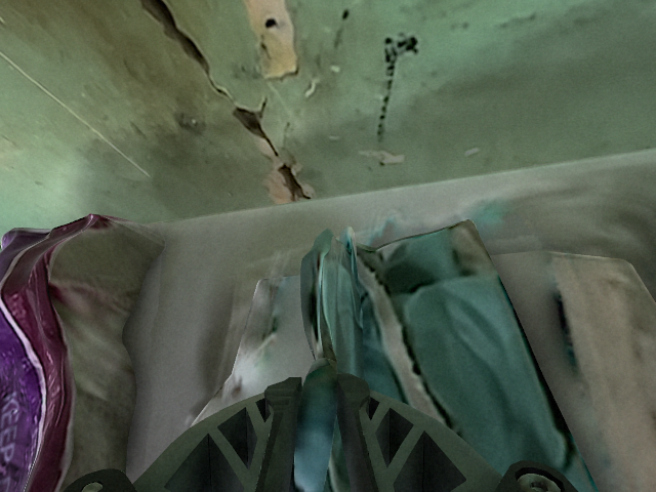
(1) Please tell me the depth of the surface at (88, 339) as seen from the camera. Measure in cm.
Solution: 26.8
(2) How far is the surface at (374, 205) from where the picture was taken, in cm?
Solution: 28.4
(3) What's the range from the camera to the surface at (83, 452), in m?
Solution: 0.228
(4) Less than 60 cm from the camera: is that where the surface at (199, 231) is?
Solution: yes
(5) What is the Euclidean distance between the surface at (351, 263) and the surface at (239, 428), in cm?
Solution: 13.1
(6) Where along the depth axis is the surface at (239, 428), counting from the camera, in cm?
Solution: 8.8
